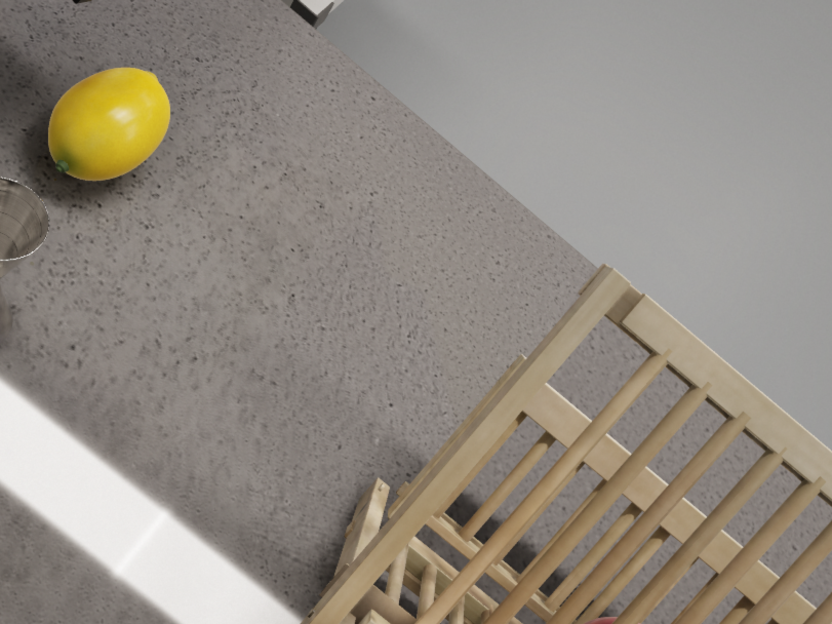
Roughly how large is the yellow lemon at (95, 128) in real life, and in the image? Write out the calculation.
Actual size ≈ 7.7 cm
Edges: (48, 145), (169, 103)
Size in pixels = √((169 - 48)² + (145 - 103)²) = 128 px
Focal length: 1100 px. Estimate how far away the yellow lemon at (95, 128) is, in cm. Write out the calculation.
Distance from the camera = focal length × actual size / size in pixels = 1100 × 7.7 / 128 = 66.2 cm
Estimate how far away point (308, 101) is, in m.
0.798
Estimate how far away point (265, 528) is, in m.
0.643
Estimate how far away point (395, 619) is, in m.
0.505
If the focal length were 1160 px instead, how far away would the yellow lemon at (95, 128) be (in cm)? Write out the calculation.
Distance from the camera = focal length × actual size / size in pixels = 1160 × 7.7 / 128 = 69.8 cm
